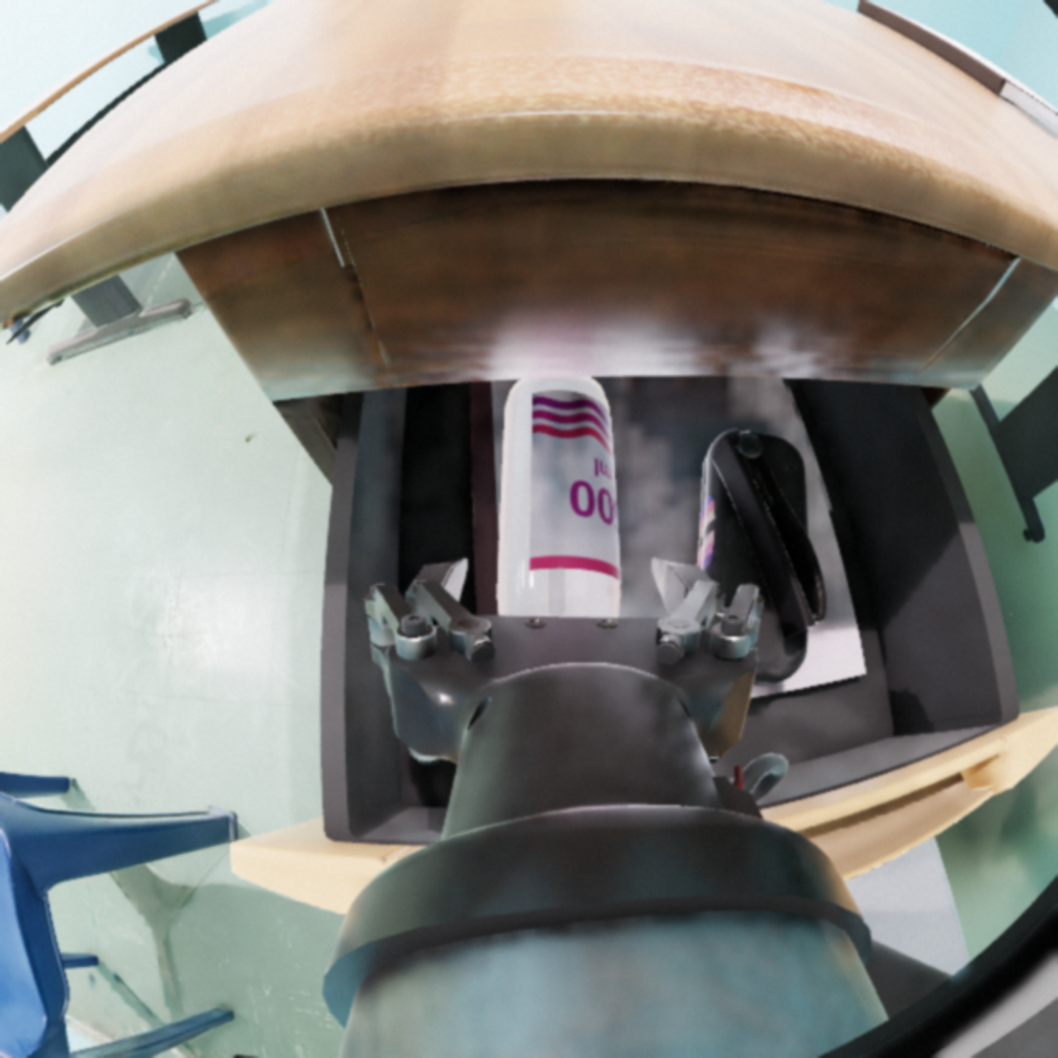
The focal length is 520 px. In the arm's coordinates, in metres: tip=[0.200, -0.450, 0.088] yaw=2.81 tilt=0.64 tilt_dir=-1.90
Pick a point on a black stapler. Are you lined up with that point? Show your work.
Black stapler: at (749, 481)
Spot straight below the gripper: (555, 595)
Gap right in the image ≈ 0.099 m
Gap up in the image ≈ 0.042 m
Image right, in the arm's axes = (cos(yaw), sin(yaw)) = (cos(2.81), sin(2.81)) = (-0.946, 0.326)
Image up, in the arm's axes = (-sin(yaw), cos(yaw)) = (-0.326, -0.946)
Move = gap right * image right + gap up * image up = 0.099 * (-0.946, 0.326) + 0.042 * (-0.326, -0.946) = (-0.107, -0.007) m
Goal = tip + move = (0.200, -0.450) + (-0.107, -0.007) = (0.093, -0.457) m
Length of the move = sqrt((-0.107)^2 + (-0.007)^2) = 0.107 m
Lined up (within 0.02 m)? 0.107 >= 0.02, so no
